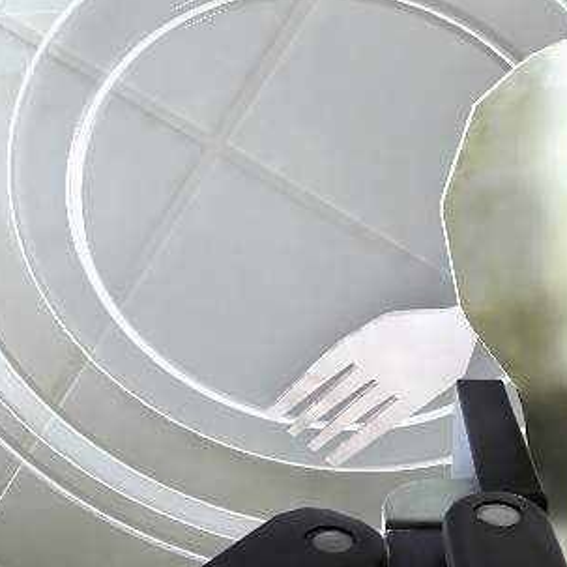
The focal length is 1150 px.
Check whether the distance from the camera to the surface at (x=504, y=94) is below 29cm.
Yes
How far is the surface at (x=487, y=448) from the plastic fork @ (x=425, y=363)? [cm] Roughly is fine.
I get 11cm.
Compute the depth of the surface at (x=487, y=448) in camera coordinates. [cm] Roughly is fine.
Estimated at 15cm.
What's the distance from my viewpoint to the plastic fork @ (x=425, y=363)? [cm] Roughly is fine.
It's roughly 26cm from the lens.
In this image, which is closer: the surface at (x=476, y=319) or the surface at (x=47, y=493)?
The surface at (x=476, y=319), I think.
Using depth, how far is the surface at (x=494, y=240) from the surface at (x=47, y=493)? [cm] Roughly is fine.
Estimated: 19cm.
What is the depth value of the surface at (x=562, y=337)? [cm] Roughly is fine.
It's roughly 15cm from the lens.
